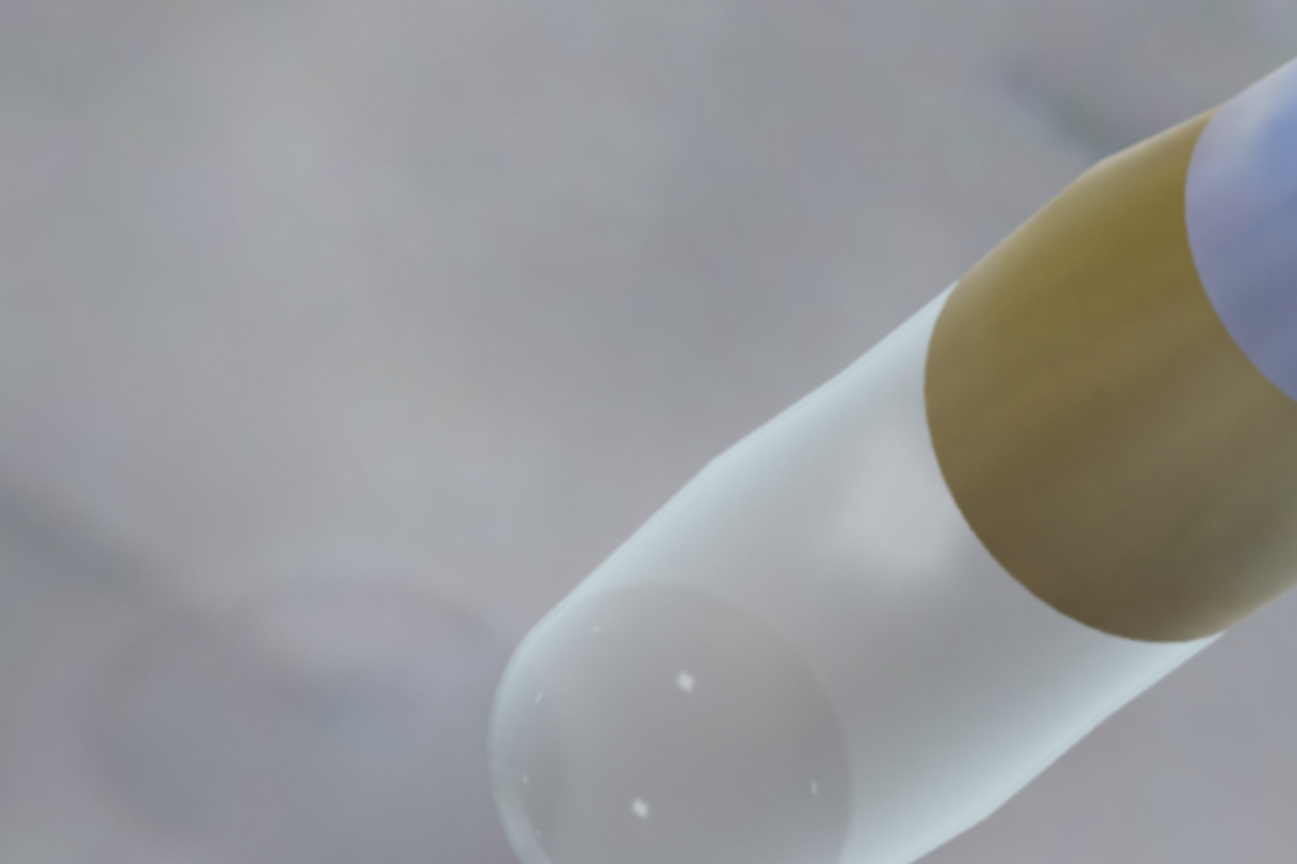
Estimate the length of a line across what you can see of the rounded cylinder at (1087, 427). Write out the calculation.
Actual span ≈ 5.6 cm
Opposite edges: (971, 269), (1234, 627)
Span in the image = √((1234 − 971)² + (627 − 269)²) = 444 px
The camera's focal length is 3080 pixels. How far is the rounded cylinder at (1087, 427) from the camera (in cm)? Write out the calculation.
Depth = focal length × actual span / span in the image = 3080 × 5.6 / 444 = 38.8 cm
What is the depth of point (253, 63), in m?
0.556
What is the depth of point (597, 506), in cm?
54.9
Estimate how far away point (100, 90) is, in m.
0.540
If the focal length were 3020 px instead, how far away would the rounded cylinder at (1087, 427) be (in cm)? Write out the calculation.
Depth = focal length × actual span / span in the image = 3020 × 5.6 / 444 = 38.1 cm
